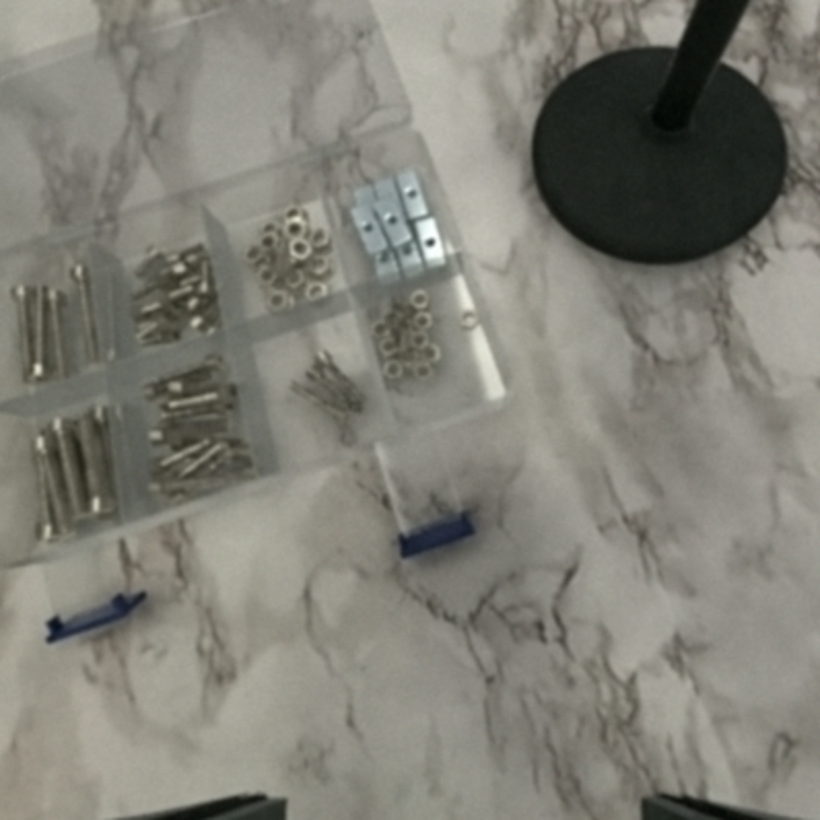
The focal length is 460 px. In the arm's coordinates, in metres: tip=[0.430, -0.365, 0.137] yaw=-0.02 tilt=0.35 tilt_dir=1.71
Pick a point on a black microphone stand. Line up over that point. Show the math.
Black microphone stand: pixel (670, 143)
Where the gripper would land: (475, 641)
Error right in the picture ~ 0.081 m
Error up in the picture ~ 0.191 m
Picture right, in the arm's axes = (cos(yaw), sin(yaw)) = (cos(-0.02), sin(-0.02)) = (1.000, -0.020)
Picture up, in the arm's axes = (-sin(yaw), cos(yaw)) = (0.020, 1.000)
Move = error right * picture right + error up * picture up = 0.081 * (1.000, -0.020) + 0.191 * (0.020, 1.000) = (0.085, 0.189) m
Target = tip + move = (0.430, -0.365) + (0.085, 0.189) = (0.515, -0.176) m
Distance to move = sqrt(0.085**2 + 0.189**2) = 0.207 m
Lined up already (within 0.02 m)? 0.207 >= 0.02, so no
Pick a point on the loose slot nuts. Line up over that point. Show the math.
Loose slot nuts: pixel (365, 194)
Where the gripper would land: (475, 641)
Error right in the picture ~ -0.049 m
Error up in the picture ~ 0.182 m
Picture right, in the arm's axes = (cos(yaw), sin(yaw)) = (cos(-0.02), sin(-0.02)) = (1.000, -0.020)
Picture up, in the arm's axes = (-sin(yaw), cos(yaw)) = (0.020, 1.000)
Move = error right * picture right + error up * picture up = -0.049 * (1.000, -0.020) + 0.182 * (0.020, 1.000) = (-0.045, 0.183) m
Target = tip + move = (0.430, -0.365) + (-0.045, 0.183) = (0.385, -0.182) m
Distance to move = sqrt((-0.045)**2 + 0.183**2) = 0.188 m
Lined up already (within 0.02 m)? 0.188 >= 0.02, so no
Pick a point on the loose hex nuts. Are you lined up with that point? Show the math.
Loose hex nuts: pixel (402, 340)
Where the gripper would land: (475, 641)
Error right in the picture ~ -0.028 m
Error up in the picture ~ 0.109 m
Picture right, in the arm's axes = (cos(yaw), sin(yaw)) = (cos(-0.02), sin(-0.02)) = (1.000, -0.020)
Picture up, in the arm's axes = (-sin(yaw), cos(yaw)) = (0.020, 1.000)
Move = error right * picture right + error up * picture up = -0.028 * (1.000, -0.020) + 0.109 * (0.020, 1.000) = (-0.026, 0.110) m
Target = tip + move = (0.430, -0.365) + (-0.026, 0.110) = (0.404, -0.255) m
Distance to move = sqrt((-0.026)**2 + 0.110**2) = 0.113 m
Lined up (within 0.02 m)? 0.113 >= 0.02, so no
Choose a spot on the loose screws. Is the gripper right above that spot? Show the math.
Loose screws: pixel (192, 386)
Where the gripper would land: (475, 641)
Error right in the picture ~ -0.112 m
Error up in the picture ~ 0.093 m
Picture right, in the arm's axes = (cos(yaw), sin(yaw)) = (cos(-0.02), sin(-0.02)) = (1.000, -0.020)
Picture up, in the arm's axes = (-sin(yaw), cos(yaw)) = (0.020, 1.000)
Move = error right * picture right + error up * picture up = -0.112 * (1.000, -0.020) + 0.093 * (0.020, 1.000) = (-0.110, 0.095) m
Target = tip + move = (0.430, -0.365) + (-0.110, 0.095) = (0.320, -0.270) m
Distance to move = sqrt((-0.110)**2 + 0.095**2) = 0.145 m
Lined up (within 0.02 m)? 0.145 >= 0.02, so no
